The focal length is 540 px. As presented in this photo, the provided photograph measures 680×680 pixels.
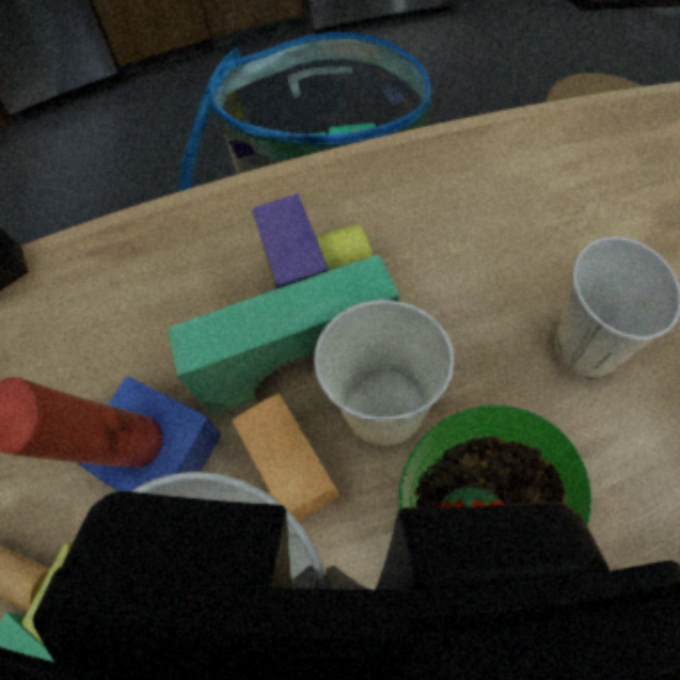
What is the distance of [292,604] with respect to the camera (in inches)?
1.54

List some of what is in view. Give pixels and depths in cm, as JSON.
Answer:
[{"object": "purple block", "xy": [292, 223], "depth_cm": 37.8}, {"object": "long green block", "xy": [239, 344], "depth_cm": 33.6}]

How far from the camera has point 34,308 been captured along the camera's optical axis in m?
0.46

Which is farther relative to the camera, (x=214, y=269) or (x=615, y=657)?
(x=214, y=269)

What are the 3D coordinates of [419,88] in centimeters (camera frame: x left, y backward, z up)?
(-10.9, -67.2, 34.0)

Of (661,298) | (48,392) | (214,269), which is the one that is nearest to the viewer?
(48,392)

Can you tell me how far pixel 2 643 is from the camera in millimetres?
286

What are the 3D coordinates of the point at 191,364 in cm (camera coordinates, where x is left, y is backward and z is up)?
(9.4, -33.3, -1.6)

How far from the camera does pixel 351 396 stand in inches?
15.25

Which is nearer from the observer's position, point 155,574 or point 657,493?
point 155,574

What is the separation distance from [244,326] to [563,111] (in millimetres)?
430

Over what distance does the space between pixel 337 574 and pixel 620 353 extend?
275mm

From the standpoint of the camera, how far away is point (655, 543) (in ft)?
1.05

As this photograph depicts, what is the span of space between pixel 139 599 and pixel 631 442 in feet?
1.31

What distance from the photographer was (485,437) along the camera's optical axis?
0.36 m

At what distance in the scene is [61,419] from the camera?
237mm

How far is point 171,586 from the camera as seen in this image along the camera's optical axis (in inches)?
1.55

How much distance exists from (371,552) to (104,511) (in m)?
0.32
